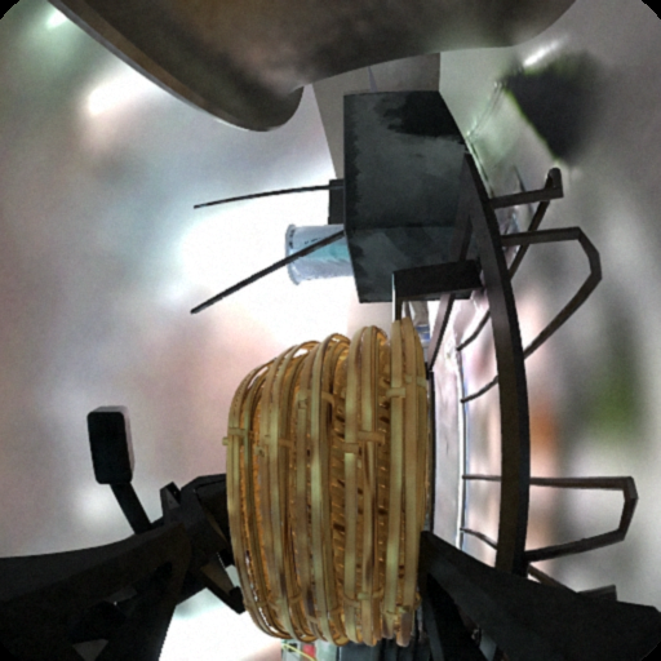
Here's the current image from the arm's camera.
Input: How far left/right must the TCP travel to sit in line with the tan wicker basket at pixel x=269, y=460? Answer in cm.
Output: 0.9 centimeters left, approximately.
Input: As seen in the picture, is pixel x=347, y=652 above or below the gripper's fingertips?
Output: In the picture, pixel x=347, y=652 is below the gripper's fingertips.
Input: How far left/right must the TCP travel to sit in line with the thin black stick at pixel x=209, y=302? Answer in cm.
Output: 12.1 centimeters left, approximately.
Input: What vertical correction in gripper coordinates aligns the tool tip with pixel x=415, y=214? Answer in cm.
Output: Go 13.0 centimeters up.
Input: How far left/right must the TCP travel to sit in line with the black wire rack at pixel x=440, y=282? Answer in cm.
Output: 5.0 centimeters right, approximately.
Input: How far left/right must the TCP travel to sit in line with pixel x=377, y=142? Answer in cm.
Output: 4.5 centimeters right, approximately.
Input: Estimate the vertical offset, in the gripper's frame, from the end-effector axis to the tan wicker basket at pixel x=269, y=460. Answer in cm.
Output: Shift 2.9 centimeters up.
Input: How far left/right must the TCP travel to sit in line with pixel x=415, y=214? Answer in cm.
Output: 5.9 centimeters right, approximately.
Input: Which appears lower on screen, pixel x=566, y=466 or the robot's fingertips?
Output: In the photo, the robot's fingertips appear lower than pixel x=566, y=466.
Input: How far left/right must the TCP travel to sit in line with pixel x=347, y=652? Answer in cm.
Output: 2.0 centimeters right, approximately.
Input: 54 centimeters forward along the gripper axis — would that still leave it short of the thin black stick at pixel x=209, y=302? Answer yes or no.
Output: no
